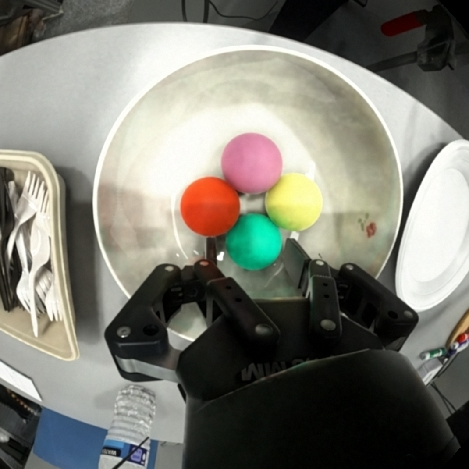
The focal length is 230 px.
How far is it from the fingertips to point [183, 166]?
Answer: 7.7 cm
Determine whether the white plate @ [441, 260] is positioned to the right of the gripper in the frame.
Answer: yes
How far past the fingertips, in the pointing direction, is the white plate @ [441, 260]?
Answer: 1.6 cm
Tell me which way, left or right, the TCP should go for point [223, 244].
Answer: left
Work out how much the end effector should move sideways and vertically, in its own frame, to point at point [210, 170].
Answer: 3.0 cm to the left, 5.6 cm up
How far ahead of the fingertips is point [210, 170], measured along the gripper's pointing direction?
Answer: 1.2 cm
